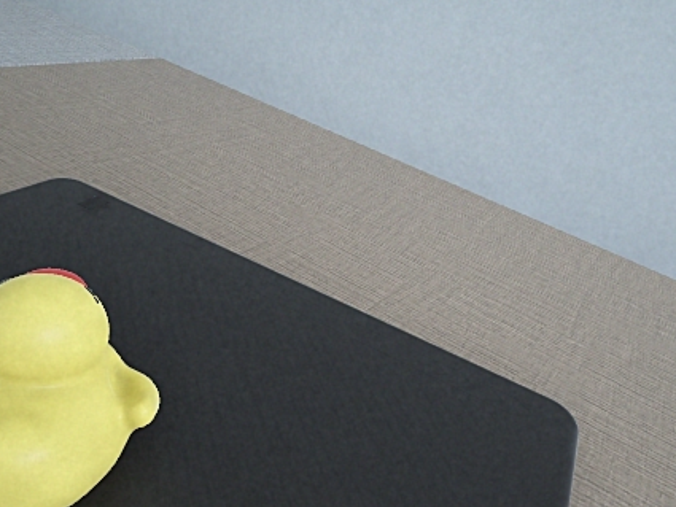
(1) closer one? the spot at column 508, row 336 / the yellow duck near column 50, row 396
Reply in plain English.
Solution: Going with the yellow duck near column 50, row 396.
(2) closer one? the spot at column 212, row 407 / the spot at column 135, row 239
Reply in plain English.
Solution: Going with the spot at column 212, row 407.
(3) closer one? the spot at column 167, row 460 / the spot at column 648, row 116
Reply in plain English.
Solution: Going with the spot at column 167, row 460.
